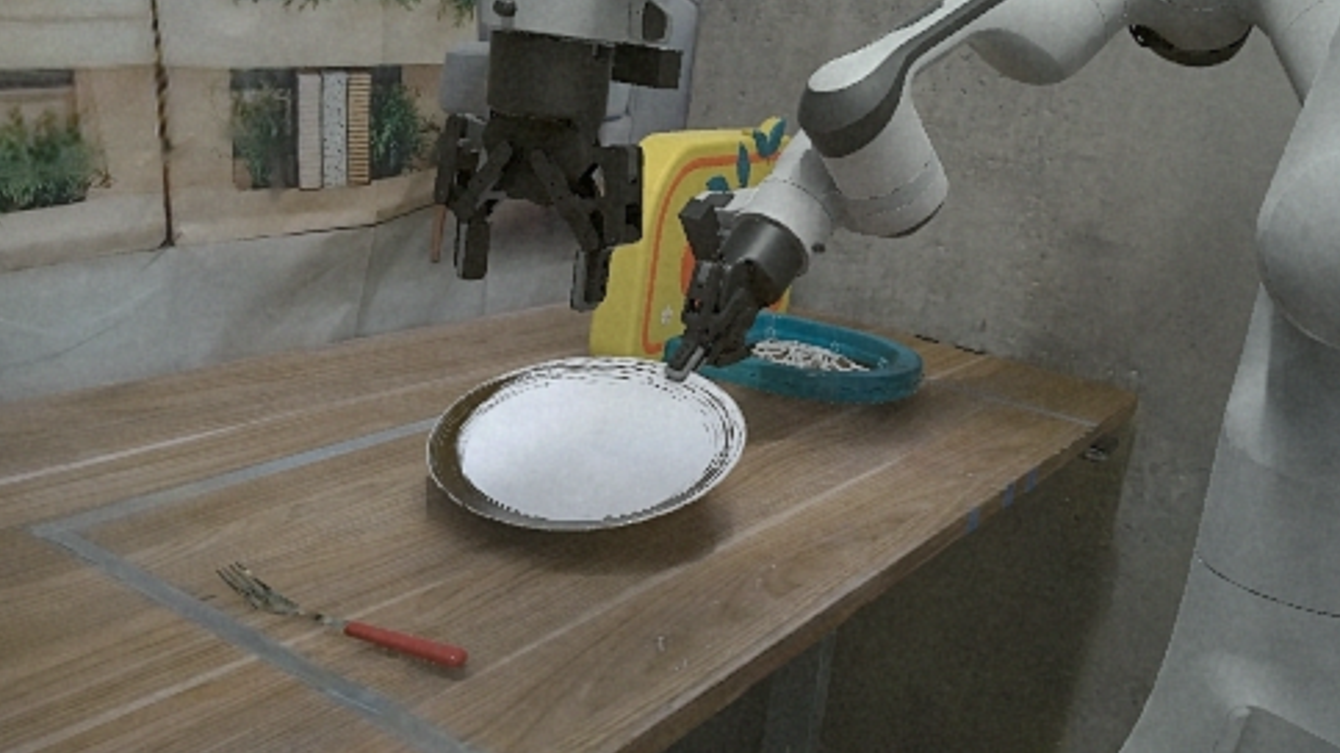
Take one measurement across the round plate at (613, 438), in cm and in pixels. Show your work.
Actual size ~ 26.2 cm
Edges: (426, 444), (744, 444)
Apparent size = 744 - 426 = 318 px
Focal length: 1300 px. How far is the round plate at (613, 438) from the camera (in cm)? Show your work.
Distance = focal length * actual size / apparent size = 1300 * 26.2 / 318 = 107.1 cm
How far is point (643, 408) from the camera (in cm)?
114.0
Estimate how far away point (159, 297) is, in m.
1.305
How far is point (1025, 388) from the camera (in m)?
1.697
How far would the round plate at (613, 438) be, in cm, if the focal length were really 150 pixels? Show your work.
Distance = focal length * actual size / apparent size = 150 * 26.2 / 318 = 12.4 cm
